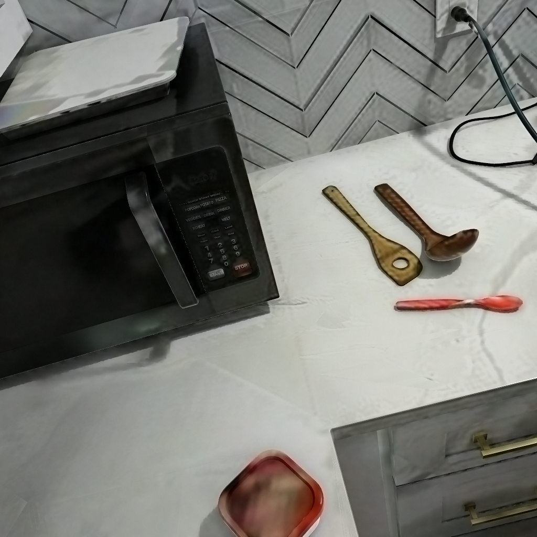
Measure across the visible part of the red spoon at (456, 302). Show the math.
True span ≈ 16.6 cm
Edges: (396, 302), (522, 302)
Apparent span = 522 - 396 = 126 px
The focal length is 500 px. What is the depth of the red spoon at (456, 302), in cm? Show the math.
Depth = focal length · true span / apparent span = 500 · 16.6 / 126 = 65.9 cm
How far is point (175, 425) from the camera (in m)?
0.662
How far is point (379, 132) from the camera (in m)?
1.068
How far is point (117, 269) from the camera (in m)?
0.661
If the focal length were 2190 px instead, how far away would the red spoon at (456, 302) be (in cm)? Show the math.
Depth = focal length · true span / apparent span = 2190 · 16.6 / 126 = 288.5 cm
